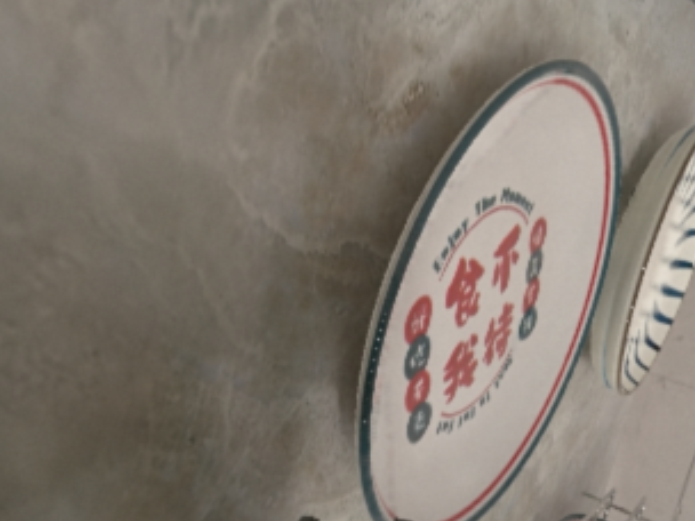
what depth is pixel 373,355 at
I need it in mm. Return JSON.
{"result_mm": 142}

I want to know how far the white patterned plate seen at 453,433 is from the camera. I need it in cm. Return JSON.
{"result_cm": 24.0}

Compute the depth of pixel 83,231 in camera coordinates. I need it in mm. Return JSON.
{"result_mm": 103}

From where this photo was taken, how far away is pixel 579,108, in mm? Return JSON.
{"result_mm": 215}

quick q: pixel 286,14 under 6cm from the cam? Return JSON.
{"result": false}

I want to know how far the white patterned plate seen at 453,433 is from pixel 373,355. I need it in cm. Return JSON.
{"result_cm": 12.0}

